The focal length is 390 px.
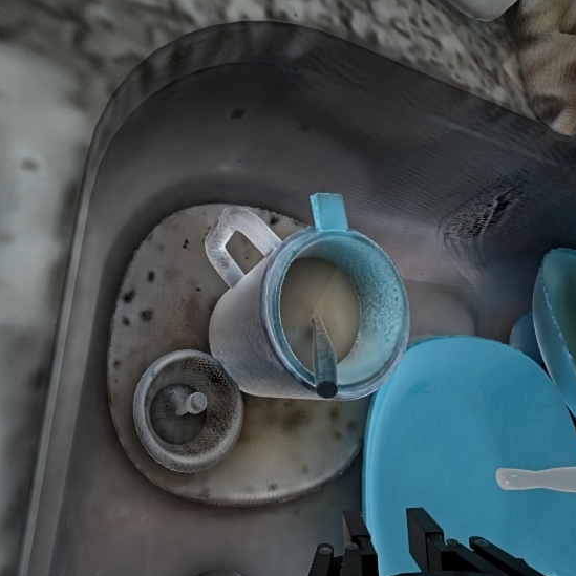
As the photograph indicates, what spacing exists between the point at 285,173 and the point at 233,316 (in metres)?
0.114

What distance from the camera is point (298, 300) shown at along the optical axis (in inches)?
8.00

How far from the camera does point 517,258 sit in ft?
1.345

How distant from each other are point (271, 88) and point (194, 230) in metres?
0.105

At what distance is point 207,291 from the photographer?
25.3cm

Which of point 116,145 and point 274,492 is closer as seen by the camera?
point 116,145

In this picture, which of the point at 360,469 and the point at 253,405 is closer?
the point at 253,405

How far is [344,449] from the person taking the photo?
26.1 centimetres

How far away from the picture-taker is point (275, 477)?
23.9 cm

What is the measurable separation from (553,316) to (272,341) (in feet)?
0.864

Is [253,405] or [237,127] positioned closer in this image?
[237,127]

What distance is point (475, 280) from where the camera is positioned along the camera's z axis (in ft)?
1.271

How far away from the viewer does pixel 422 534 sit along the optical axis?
15.5 centimetres

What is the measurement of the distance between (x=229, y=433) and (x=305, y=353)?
0.215 ft

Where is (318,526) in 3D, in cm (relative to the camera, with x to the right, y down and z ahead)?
(1.9, 15.2, 25.7)

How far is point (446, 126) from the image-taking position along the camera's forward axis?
22.3 centimetres

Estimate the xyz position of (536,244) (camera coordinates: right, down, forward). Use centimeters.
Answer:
(25.1, -4.5, 39.3)
